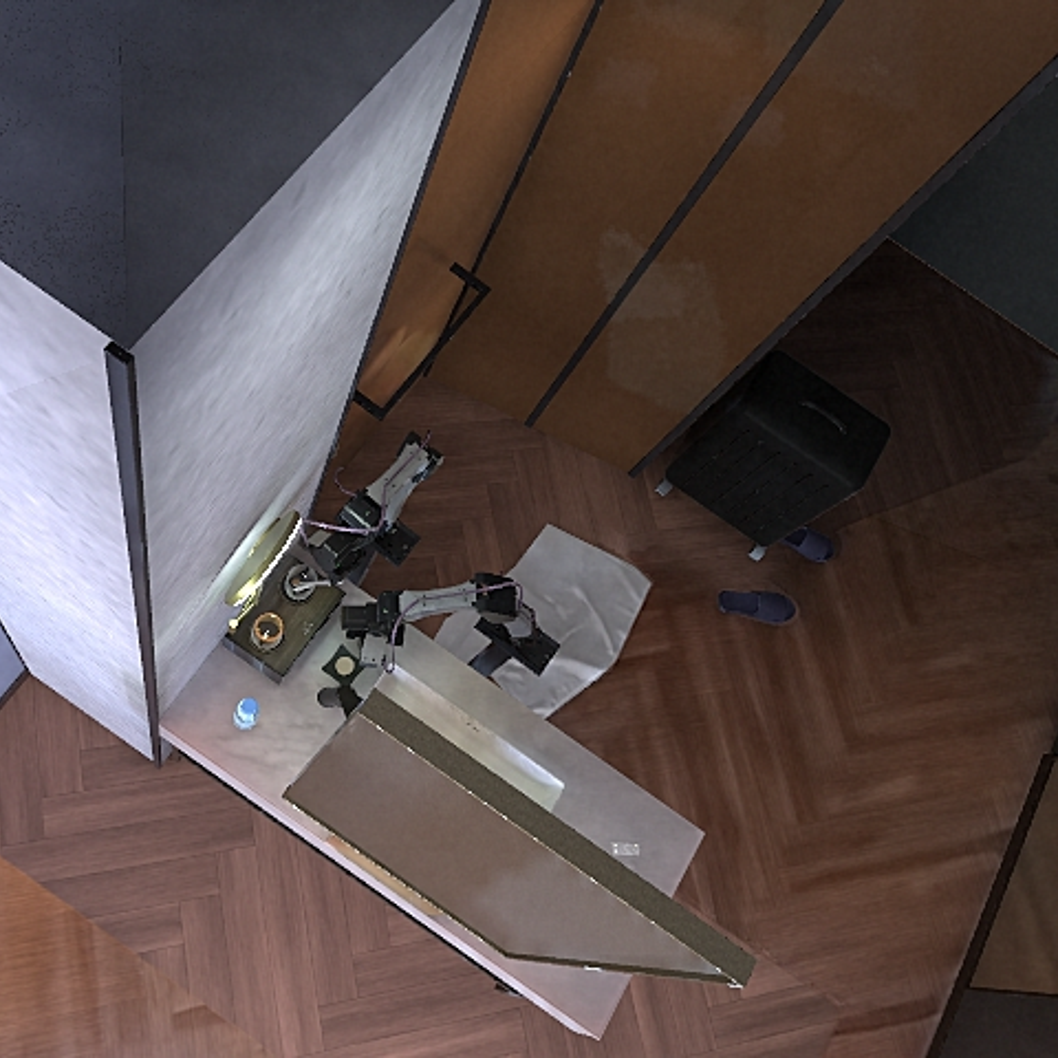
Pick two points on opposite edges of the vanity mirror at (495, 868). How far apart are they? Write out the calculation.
Actual size ≈ 61.3 cm
Endpoints: (322, 745), (646, 976)
Size in pixels = √((646 − 322)² + (976 − 745)²) = 398 px
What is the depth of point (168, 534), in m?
1.44
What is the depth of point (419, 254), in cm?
248.9
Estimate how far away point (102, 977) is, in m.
3.12
